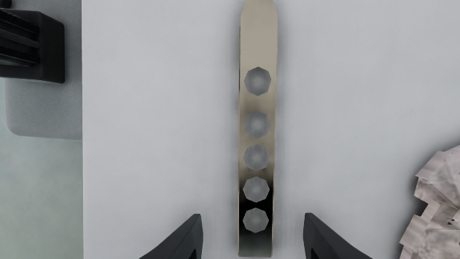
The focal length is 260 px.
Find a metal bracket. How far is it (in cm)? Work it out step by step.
Location: (262, 48)
Edges: (238, 125), (276, 126)
Span in pixels = √((276 - 238)² + (126 - 125)²) = 38 px
True span ≈ 1.7 cm
Distance = focal length · true span / span in pixels = 260 · 1.7 / 38 = 11.6 cm
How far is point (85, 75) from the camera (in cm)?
12.5
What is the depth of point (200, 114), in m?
0.13
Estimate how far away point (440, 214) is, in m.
0.12
